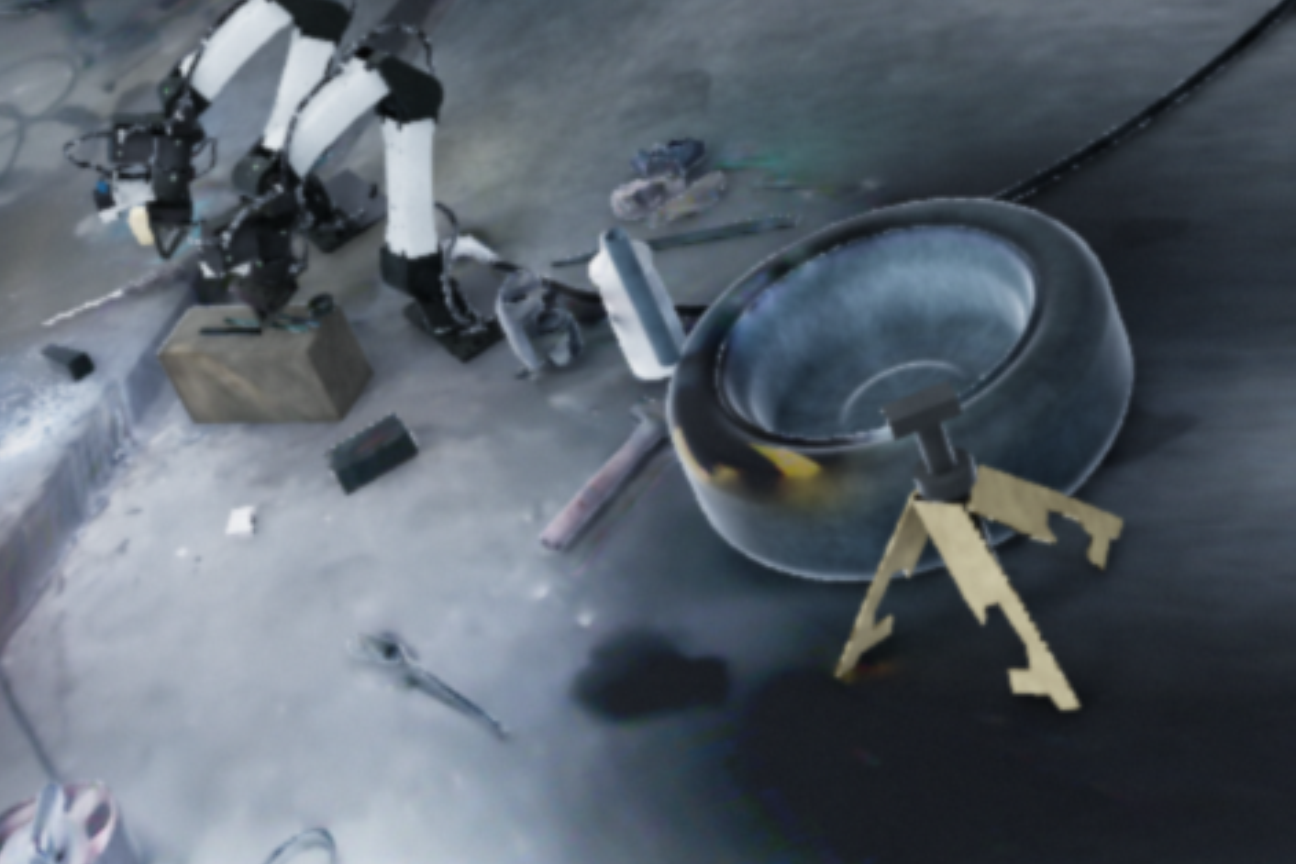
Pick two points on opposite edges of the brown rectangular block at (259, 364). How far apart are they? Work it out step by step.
True size ~ 29.8 cm
Edge pixels: (162, 367), (368, 362)
Size in the image = sqrt((368 - 162)**2 + (367 - 362)**2) = 206 px
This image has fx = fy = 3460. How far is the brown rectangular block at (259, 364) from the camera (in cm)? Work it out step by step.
Depth = focal length * true size / size in the image = 3460 * 29.8 / 206 = 500.5 cm
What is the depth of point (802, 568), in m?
4.162
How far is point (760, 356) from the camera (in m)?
4.357
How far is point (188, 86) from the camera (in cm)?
509.1
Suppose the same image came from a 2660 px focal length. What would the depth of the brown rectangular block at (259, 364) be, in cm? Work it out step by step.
Depth = focal length * true size / size in the image = 2660 * 29.8 / 206 = 384.8 cm
